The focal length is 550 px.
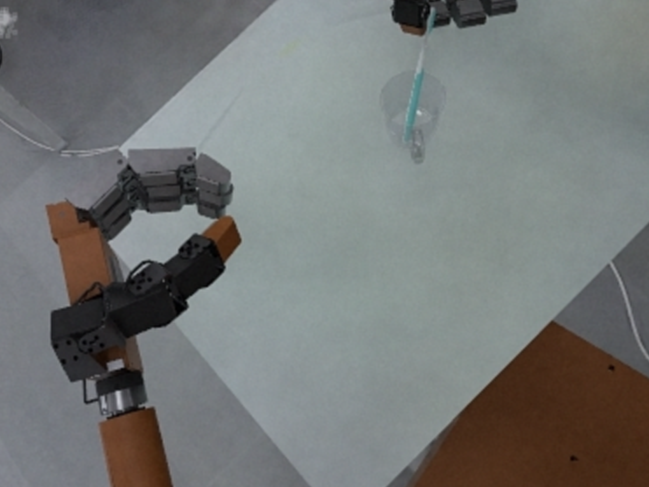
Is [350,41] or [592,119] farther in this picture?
[350,41]

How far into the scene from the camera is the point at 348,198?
0.759 metres

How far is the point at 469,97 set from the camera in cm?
78.0

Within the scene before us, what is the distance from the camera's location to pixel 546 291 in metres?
0.696

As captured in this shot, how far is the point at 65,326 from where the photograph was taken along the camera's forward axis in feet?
1.285

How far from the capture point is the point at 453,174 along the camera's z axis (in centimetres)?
75.1

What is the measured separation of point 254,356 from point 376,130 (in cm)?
35.4

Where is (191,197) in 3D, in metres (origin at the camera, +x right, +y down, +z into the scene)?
(-0.142, -0.049, 0.571)

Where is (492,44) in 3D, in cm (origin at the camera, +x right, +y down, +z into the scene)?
(23.1, -27.9, 79.9)

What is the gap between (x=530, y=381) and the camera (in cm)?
108.9

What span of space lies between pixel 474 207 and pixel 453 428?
52.4 centimetres

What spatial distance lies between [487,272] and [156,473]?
45.6 cm

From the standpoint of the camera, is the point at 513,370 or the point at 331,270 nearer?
the point at 331,270

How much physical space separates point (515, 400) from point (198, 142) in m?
0.749

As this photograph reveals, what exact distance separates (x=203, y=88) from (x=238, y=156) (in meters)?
0.138

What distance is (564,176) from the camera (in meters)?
0.734

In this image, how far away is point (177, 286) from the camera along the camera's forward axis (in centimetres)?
41.6

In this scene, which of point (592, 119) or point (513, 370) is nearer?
point (592, 119)

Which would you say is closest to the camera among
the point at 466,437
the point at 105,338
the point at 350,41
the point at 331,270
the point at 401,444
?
the point at 105,338

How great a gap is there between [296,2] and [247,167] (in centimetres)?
28.8

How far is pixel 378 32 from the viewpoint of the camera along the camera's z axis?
82.8 centimetres

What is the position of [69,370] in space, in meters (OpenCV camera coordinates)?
(-0.196, 0.097, 0.402)

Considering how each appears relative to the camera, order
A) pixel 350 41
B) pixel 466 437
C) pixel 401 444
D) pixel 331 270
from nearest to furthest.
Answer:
1. pixel 401 444
2. pixel 331 270
3. pixel 350 41
4. pixel 466 437
